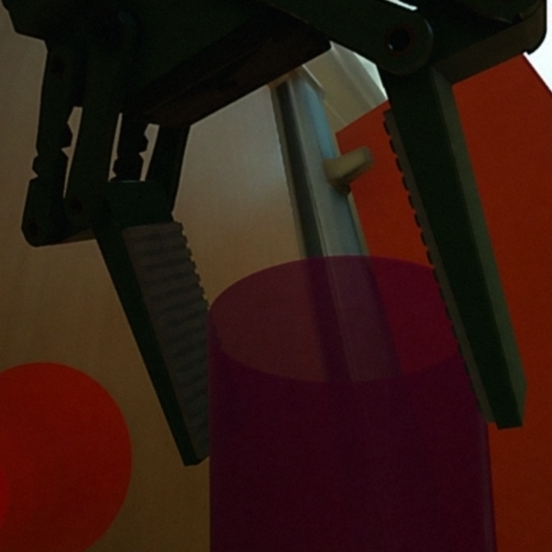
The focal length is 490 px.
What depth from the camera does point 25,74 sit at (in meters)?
0.411

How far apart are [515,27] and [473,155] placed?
62.4cm

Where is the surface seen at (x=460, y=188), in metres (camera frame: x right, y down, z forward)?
(0.036, -0.017, 0.091)

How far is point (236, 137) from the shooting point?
691 mm

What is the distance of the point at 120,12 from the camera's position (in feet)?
0.386

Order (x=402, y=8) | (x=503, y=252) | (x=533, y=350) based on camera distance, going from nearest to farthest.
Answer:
1. (x=402, y=8)
2. (x=533, y=350)
3. (x=503, y=252)

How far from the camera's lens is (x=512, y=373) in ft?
0.319

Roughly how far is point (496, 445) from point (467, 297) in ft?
1.579

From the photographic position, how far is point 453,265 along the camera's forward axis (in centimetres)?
9.4

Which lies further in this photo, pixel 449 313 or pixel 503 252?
pixel 503 252

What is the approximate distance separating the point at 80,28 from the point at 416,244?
1.902 feet

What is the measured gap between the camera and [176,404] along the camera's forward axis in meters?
0.139

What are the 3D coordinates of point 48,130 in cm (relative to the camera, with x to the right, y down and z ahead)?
(-6.1, -4.0, 13.7)

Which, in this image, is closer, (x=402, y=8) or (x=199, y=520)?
(x=402, y=8)

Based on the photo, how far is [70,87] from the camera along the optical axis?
0.130 meters

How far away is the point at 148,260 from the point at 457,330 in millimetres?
85

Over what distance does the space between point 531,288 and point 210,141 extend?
0.423 metres

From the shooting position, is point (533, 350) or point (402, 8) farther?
point (533, 350)

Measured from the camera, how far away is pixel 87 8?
128 mm

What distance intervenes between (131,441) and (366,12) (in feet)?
1.044

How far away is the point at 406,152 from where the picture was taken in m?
0.095

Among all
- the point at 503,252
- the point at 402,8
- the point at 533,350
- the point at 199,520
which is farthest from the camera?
the point at 503,252

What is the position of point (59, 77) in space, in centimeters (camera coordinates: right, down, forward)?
(-5.6, -5.3, 13.1)
